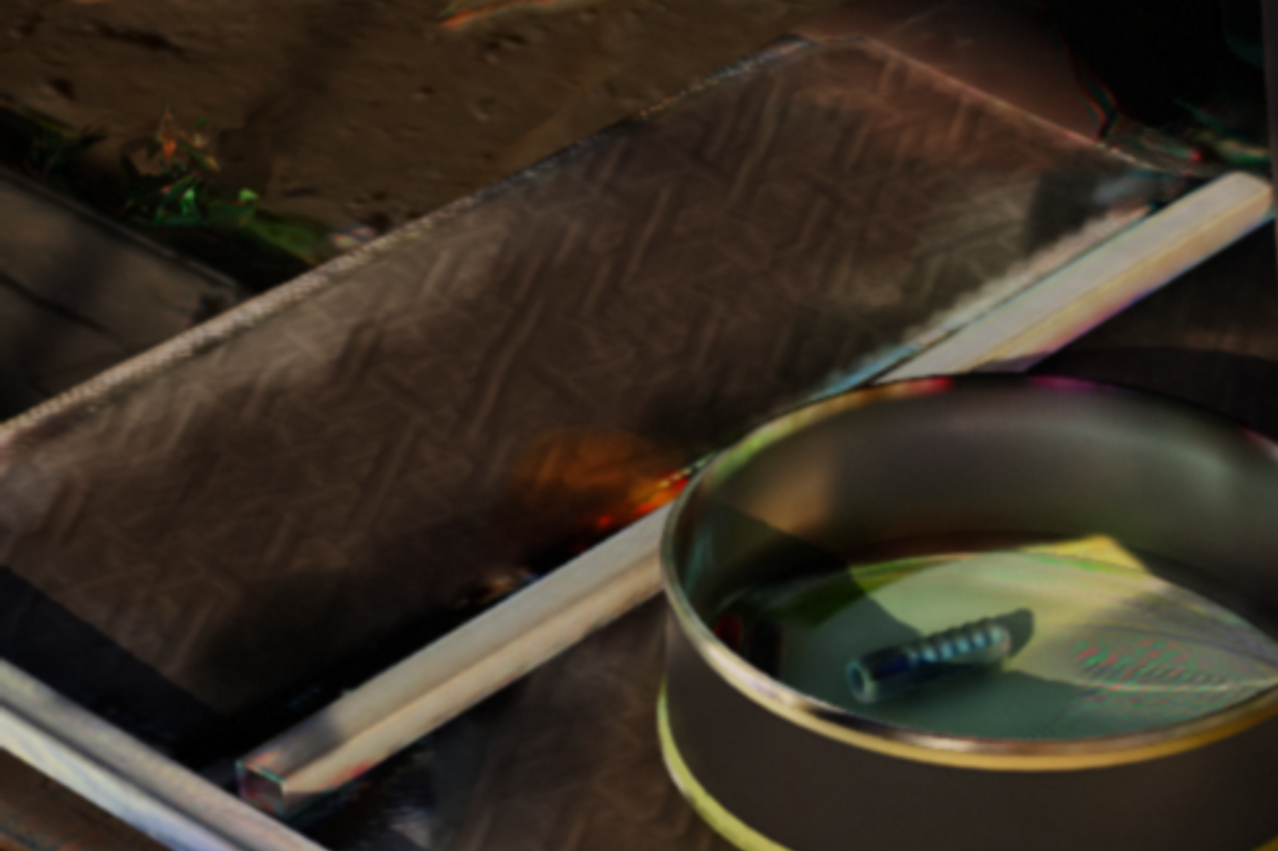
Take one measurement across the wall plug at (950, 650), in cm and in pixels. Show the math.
Actual span ≈ 3.2 cm
Edge pixels: (848, 683), (1007, 633)
Span in pixels = sqrt((1007 - 848)^2 + (683 - 633)^2) = 167 px
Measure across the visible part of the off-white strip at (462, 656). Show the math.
Actual span ≈ 1.5 cm
Edge pixels: (448, 633), (486, 697)
Span in pixels = sqrt((486 - 448)^2 + (697 - 633)^2) = 74 px
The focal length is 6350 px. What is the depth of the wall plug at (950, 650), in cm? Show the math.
Depth = focal length * actual span / span in pixels = 6350 * 3.2 / 167 = 121.7 cm
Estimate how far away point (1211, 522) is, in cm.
121.5
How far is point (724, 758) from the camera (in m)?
1.140
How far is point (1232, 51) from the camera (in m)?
1.389
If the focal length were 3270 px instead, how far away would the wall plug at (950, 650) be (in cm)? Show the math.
Depth = focal length * actual span / span in pixels = 3270 * 3.2 / 167 = 62.7 cm
